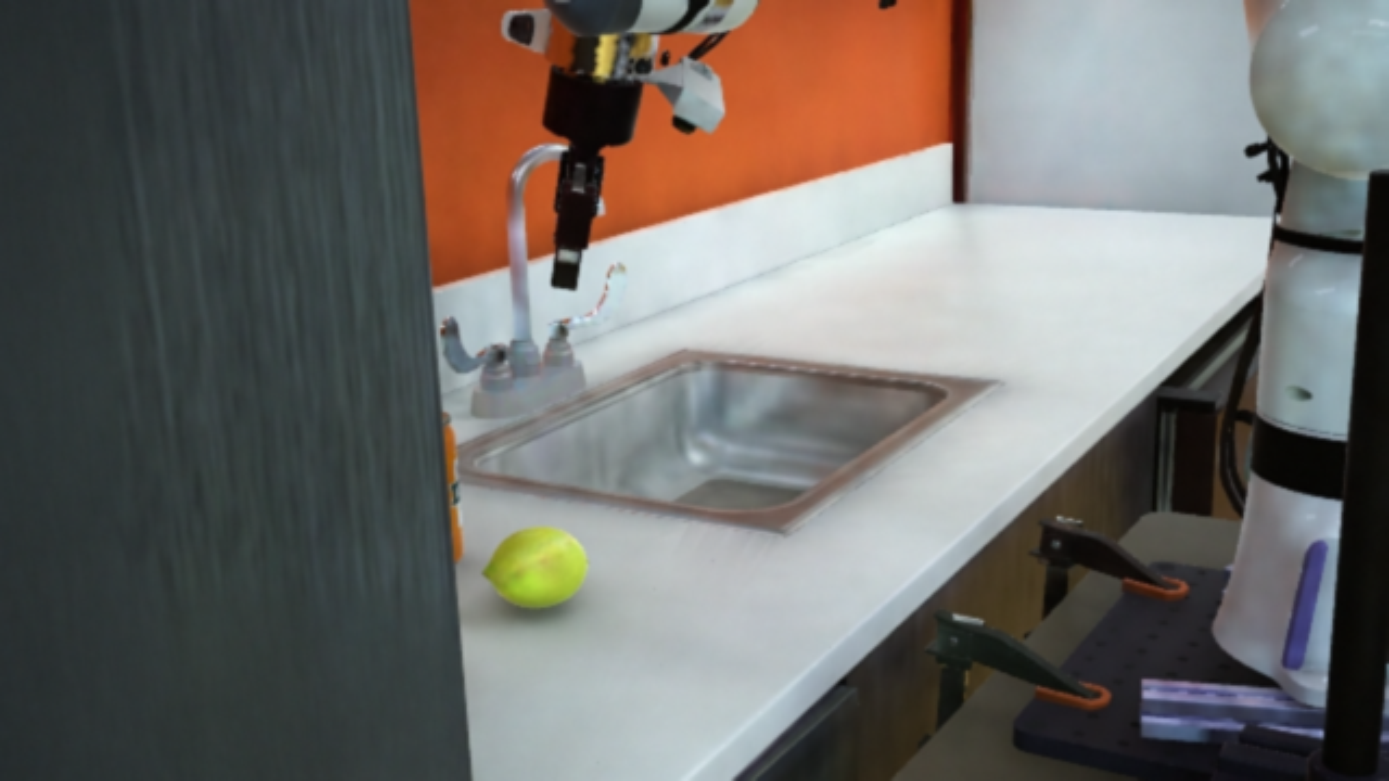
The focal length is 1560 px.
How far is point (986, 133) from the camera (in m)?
2.692
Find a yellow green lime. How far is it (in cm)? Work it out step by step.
Pixel: (524, 580)
Endpoints: (506, 600), (570, 536)
Apparent size = sqrt((570 - 506)**2 + (600 - 536)**2) = 91 px
Physical size ~ 5.8 cm
Depth = focal length * physical size / apparent size = 1560 * 5.8 / 91 = 99.4 cm
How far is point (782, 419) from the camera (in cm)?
162.7
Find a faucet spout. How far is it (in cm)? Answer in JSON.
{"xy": [515, 274], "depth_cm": 148.8}
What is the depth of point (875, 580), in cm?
104.5
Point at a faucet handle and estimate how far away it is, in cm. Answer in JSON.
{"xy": [450, 341], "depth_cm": 137.4}
